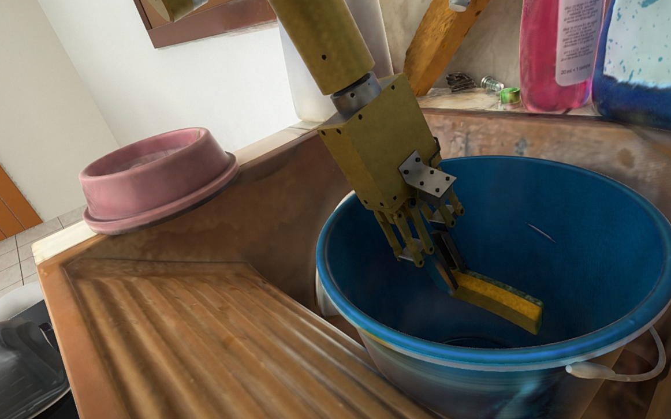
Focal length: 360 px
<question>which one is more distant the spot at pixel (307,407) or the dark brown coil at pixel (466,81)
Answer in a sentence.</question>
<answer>From the camera's viewpoint, the farther of the spot at pixel (307,407) and the dark brown coil at pixel (466,81) is the dark brown coil at pixel (466,81).</answer>
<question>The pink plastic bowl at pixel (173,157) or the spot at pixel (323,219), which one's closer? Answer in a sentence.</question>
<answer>Of the spot at pixel (323,219) and the pink plastic bowl at pixel (173,157), the one in front from the camera's view is the pink plastic bowl at pixel (173,157).</answer>
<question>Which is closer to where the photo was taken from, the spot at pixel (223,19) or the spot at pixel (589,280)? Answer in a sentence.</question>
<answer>Out of the spot at pixel (223,19) and the spot at pixel (589,280), closest to the camera is the spot at pixel (589,280).</answer>
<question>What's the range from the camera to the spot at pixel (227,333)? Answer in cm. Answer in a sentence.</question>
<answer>From where the picture was taken, the spot at pixel (227,333) is about 32.8 centimeters away.</answer>
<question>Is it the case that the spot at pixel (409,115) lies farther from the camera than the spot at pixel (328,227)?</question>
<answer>no</answer>
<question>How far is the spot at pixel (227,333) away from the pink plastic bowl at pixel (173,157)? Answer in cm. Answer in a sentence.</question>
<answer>The Euclidean distance from the spot at pixel (227,333) to the pink plastic bowl at pixel (173,157) measures 21.6 centimeters.</answer>
